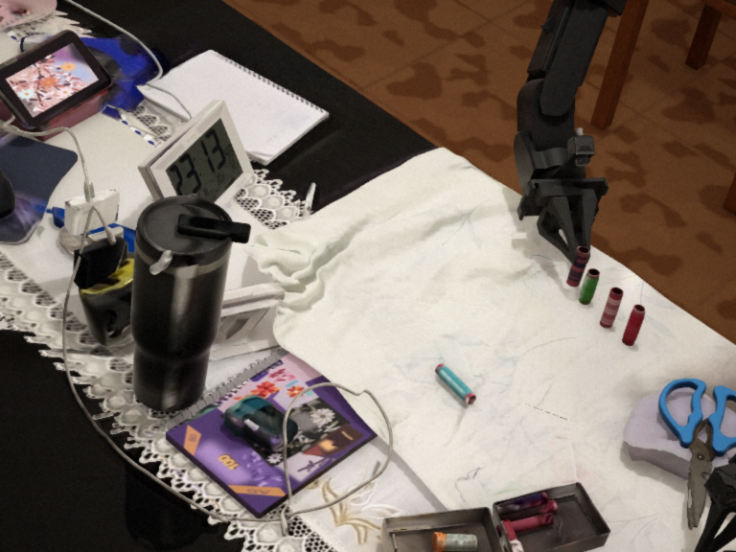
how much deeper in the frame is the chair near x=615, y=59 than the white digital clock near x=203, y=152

About 142 centimeters

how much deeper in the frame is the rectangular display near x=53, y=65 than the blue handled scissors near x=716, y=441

About 30 centimeters

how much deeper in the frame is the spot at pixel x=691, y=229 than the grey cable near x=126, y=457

About 159 centimeters

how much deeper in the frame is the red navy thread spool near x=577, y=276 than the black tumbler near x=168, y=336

About 28 centimeters

